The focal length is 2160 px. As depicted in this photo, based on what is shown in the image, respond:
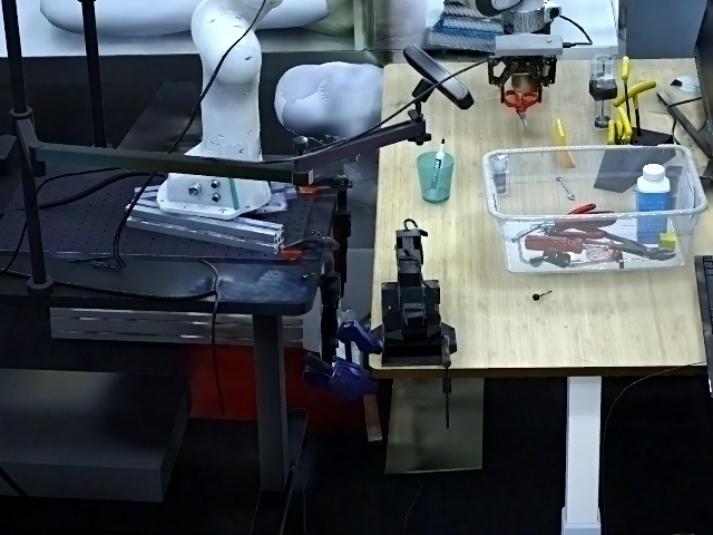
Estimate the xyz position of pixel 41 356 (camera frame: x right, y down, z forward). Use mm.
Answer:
(-767, 216, 5260)

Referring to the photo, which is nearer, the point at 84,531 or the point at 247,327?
the point at 84,531

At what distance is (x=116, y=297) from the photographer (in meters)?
4.047

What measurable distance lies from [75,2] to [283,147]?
1382 millimetres

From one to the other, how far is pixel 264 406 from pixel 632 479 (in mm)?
855

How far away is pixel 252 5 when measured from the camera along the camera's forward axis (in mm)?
4032

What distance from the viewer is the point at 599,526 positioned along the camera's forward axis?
155.53 inches

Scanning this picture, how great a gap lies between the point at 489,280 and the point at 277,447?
78.9cm

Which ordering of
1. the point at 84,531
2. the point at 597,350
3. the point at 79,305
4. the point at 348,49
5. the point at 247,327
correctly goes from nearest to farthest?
the point at 597,350 < the point at 79,305 < the point at 84,531 < the point at 348,49 < the point at 247,327

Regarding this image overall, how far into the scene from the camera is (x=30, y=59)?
16.047 feet

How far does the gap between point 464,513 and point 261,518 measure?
0.455 meters

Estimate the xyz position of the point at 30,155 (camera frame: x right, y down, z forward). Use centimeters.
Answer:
(-56.2, -19.3, 372.1)

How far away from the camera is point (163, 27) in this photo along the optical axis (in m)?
4.876

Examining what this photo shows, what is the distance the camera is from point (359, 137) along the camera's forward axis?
12.070ft

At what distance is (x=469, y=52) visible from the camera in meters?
4.845

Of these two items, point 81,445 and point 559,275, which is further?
point 81,445

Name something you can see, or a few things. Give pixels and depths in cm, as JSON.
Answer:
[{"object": "teal cup", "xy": [436, 180], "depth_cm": 418.8}, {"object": "red scissors", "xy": [524, 106], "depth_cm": 441.3}]

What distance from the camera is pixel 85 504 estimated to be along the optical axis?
4566 millimetres
